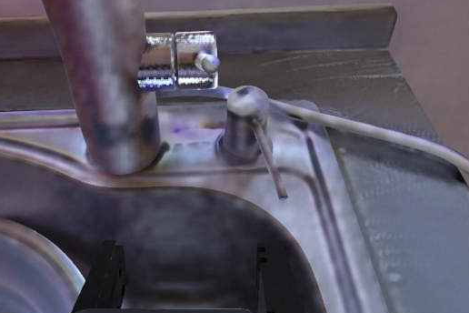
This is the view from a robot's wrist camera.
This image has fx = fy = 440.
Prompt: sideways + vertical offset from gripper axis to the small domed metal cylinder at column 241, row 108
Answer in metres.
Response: 0.025 right, 0.026 down

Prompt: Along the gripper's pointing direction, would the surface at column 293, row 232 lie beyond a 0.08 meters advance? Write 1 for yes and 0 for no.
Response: 1

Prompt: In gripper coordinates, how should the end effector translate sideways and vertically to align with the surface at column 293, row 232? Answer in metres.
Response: 0.059 right, 0.100 down

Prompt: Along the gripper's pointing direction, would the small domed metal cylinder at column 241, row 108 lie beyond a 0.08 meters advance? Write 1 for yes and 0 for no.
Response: 1

